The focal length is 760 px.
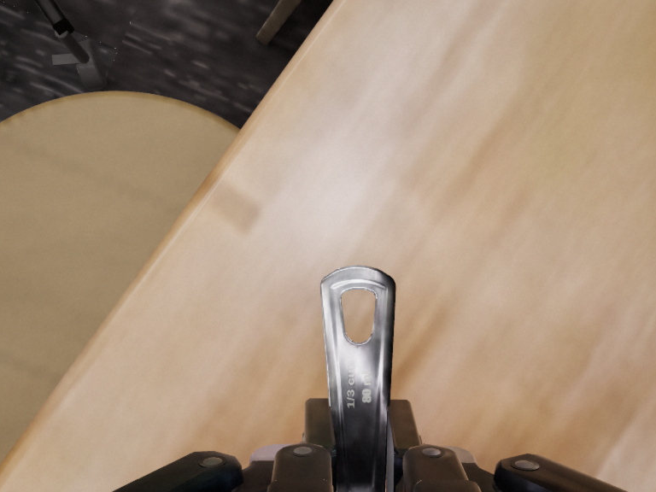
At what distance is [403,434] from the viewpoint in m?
0.178

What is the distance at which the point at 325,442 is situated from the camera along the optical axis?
171 mm

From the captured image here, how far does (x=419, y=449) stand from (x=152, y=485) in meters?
0.056

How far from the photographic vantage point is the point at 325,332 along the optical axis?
19.9cm

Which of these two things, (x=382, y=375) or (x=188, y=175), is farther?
(x=188, y=175)

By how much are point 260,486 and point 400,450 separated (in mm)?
33

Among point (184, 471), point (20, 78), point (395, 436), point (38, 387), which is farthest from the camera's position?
point (20, 78)

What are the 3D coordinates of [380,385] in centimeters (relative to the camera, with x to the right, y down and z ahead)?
(1.4, 3.6, 19.7)

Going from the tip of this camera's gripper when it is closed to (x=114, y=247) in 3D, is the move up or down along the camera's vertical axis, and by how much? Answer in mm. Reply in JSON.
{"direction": "up", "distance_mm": 51}

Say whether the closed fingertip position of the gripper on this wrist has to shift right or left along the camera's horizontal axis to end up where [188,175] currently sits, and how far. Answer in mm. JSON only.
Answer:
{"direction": "left", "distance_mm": 116}

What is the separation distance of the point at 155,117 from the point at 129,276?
0.408 ft

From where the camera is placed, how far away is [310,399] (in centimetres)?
20.2

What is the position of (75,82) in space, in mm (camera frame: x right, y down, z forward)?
(-415, -269, 1243)

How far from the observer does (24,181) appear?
0.576 metres

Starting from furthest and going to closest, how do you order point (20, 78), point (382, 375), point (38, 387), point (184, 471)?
point (20, 78) → point (38, 387) → point (382, 375) → point (184, 471)

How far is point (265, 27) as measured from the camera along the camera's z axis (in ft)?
3.863

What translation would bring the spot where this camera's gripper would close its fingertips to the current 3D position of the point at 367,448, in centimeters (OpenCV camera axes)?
(0.2, 0.0, -1.0)

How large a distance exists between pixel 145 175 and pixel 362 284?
415 millimetres

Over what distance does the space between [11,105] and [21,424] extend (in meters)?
0.811

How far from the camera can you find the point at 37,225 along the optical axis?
0.575m

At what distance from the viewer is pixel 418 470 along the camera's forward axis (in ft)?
0.494

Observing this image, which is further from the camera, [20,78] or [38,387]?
[20,78]

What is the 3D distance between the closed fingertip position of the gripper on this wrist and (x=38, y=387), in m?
0.431

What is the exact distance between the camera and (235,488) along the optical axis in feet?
0.498

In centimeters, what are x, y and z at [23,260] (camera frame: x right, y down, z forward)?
(-23.1, 1.1, 57.3)

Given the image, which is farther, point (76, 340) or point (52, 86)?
point (52, 86)
